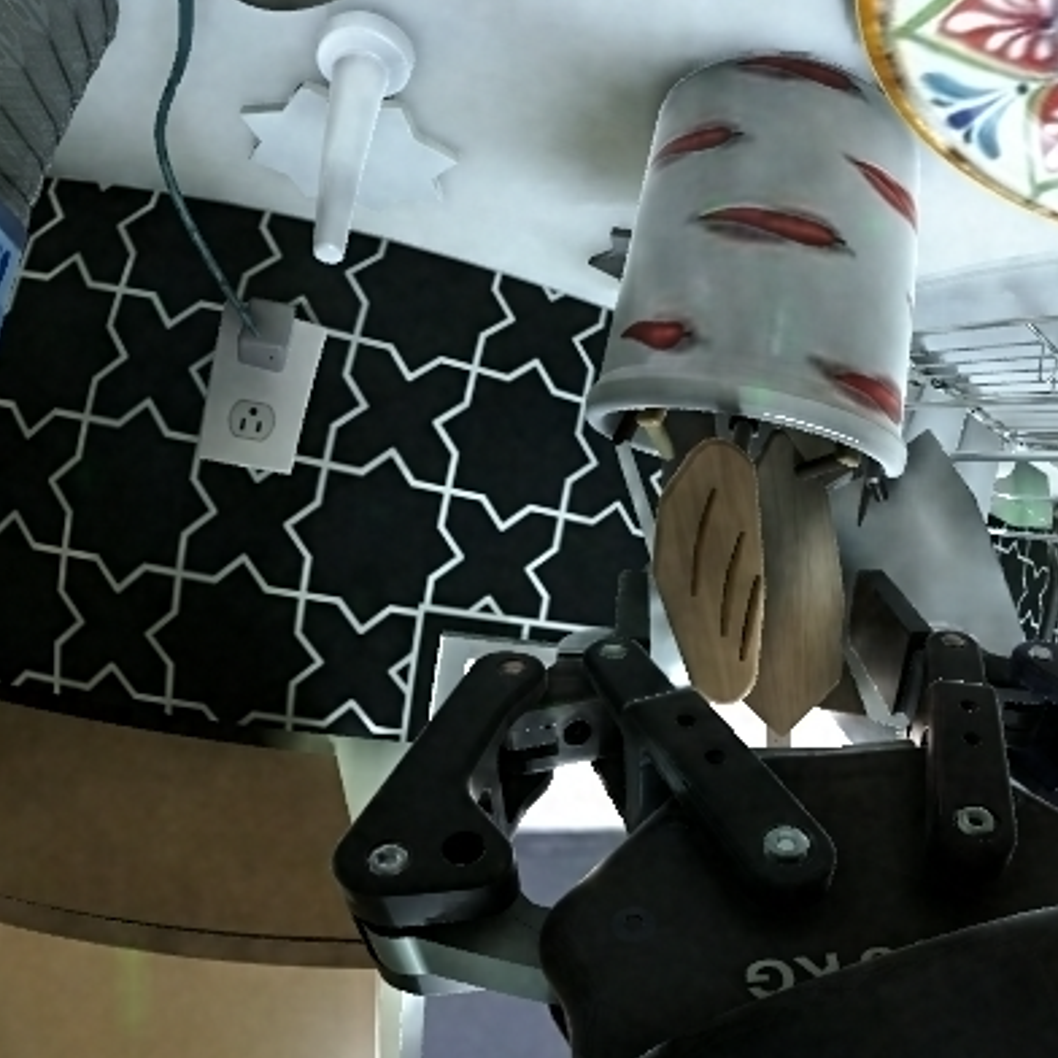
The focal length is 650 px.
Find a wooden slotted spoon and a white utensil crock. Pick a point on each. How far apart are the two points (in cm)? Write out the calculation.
Wooden slotted spoon: pixel (713, 554), depth ~ 19.3 cm
White utensil crock: pixel (738, 147), depth ~ 22.0 cm
Offset in the image plane ~ 16.5 cm
Depth offset = 22.0 - 19.3 = 2.7 cm
Straight-line distance = sqrt(offset in the image plane**2 + depth offset**2) = sqrt(16.5**2 + 2.7**2) = 16.7 cm
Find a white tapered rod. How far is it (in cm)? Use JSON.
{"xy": [363, 74], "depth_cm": 22.7}
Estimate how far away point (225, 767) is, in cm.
40.9
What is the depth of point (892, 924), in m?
0.06
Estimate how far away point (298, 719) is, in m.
0.49
